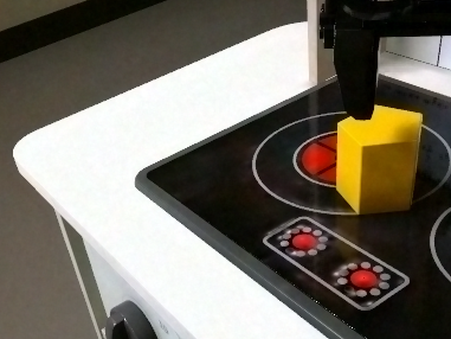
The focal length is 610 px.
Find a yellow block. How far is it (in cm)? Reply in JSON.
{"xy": [377, 144], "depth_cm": 27.4}
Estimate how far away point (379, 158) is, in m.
0.28
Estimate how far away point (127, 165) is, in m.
0.38
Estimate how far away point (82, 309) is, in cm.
110.2
